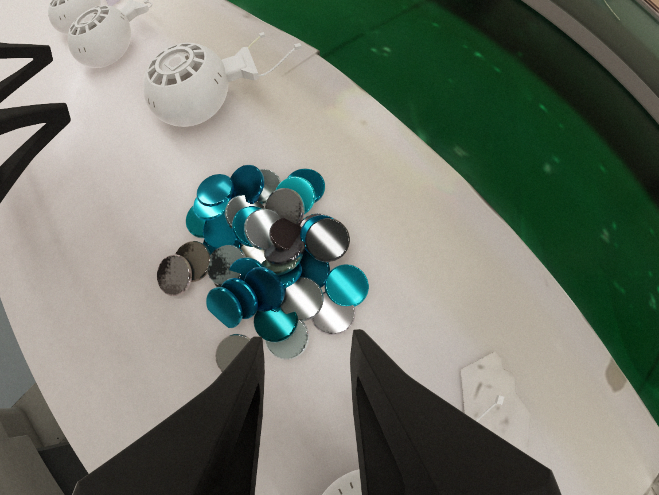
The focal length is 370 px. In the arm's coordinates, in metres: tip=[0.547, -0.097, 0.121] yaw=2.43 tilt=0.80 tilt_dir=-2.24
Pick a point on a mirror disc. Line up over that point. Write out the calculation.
Mirror disc: pixel (344, 292)
Spot straight below the gripper: (313, 355)
Error right in the image ≈ 0.019 m
Error up in the image ≈ 0.038 m
Image right, in the arm's axes = (cos(yaw), sin(yaw)) = (cos(2.43), sin(2.43)) = (-0.757, 0.653)
Image up, in the arm's axes = (-sin(yaw), cos(yaw)) = (-0.653, -0.757)
Move = error right × image right + error up × image up = 0.019 × (-0.757, 0.653) + 0.038 × (-0.653, -0.757) = (-0.039, -0.016) m
Goal = tip + move = (0.547, -0.097) + (-0.039, -0.016) = (0.508, -0.113) m
Distance to move = √((-0.039)² + (-0.016)²) = 0.042 m
Lined up already (within 0.02 m)? 0.042 ≥ 0.02, so no
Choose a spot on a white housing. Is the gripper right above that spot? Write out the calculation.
White housing: pixel (187, 93)
Spot straight below the gripper: (313, 355)
Error right in the image ≈ -0.080 m
Error up in the image ≈ 0.165 m
Image right, in the arm's axes = (cos(yaw), sin(yaw)) = (cos(2.43), sin(2.43)) = (-0.757, 0.653)
Image up, in the arm's axes = (-sin(yaw), cos(yaw)) = (-0.653, -0.757)
Move = error right × image right + error up × image up = -0.080 × (-0.757, 0.653) + 0.165 × (-0.653, -0.757) = (-0.047, -0.177) m
Goal = tip + move = (0.547, -0.097) + (-0.047, -0.177) = (0.500, -0.274) m
Distance to move = √((-0.047)² + (-0.177)²) = 0.183 m
Lined up (within 0.02 m)? 0.183 ≥ 0.02, so no
